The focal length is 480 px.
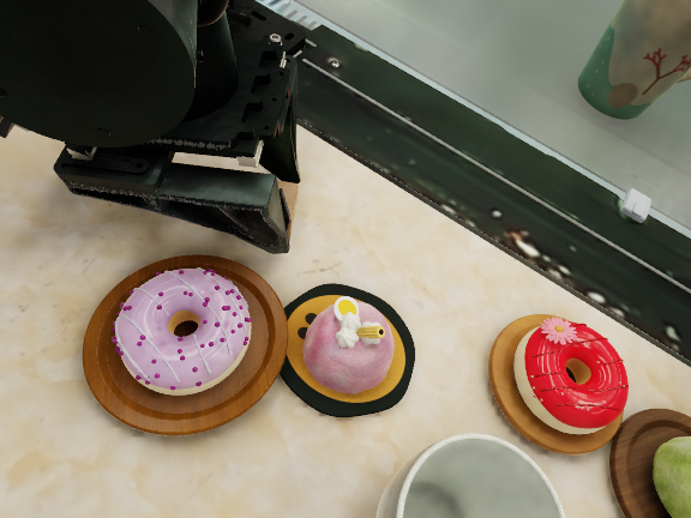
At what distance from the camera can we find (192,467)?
0.828 feet

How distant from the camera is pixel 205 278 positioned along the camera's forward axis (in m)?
0.264

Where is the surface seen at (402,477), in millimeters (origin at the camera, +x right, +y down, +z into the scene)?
(23, 87, 187)

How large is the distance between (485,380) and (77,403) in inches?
9.27

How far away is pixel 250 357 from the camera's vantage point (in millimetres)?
275

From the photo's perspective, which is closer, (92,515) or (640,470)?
(92,515)

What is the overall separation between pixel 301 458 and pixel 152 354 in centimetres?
9.7

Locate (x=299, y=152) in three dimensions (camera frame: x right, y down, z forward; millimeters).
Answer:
(-35, -82, 370)

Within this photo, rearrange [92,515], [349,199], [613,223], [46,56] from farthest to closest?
[613,223], [349,199], [92,515], [46,56]

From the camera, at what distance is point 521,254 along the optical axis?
35.3 centimetres

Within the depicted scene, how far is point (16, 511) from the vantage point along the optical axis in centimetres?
23.2

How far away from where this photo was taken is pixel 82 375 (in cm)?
26.6

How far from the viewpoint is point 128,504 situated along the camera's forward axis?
0.240 m

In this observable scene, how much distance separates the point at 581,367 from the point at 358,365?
0.141m

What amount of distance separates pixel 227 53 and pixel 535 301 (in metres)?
0.256

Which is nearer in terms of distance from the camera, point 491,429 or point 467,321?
point 491,429

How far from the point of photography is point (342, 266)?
32.6 centimetres
